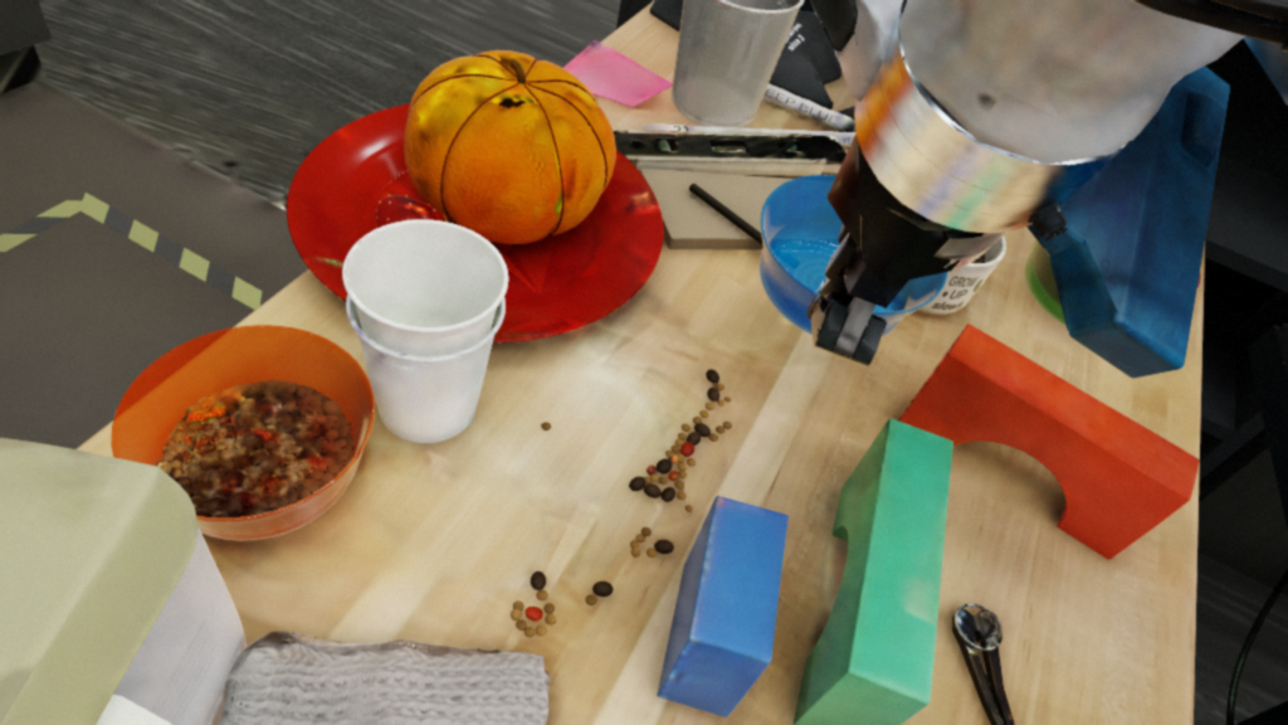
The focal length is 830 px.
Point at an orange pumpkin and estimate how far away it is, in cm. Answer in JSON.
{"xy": [544, 168], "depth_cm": 51.0}
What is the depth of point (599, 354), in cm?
54.4
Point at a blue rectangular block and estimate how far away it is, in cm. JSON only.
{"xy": [726, 636], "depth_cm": 35.5}
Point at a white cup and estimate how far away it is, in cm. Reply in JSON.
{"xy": [395, 273], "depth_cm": 44.6}
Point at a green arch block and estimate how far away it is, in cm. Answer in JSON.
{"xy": [868, 666], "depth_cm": 35.8}
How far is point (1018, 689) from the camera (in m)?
0.447
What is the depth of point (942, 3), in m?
0.247
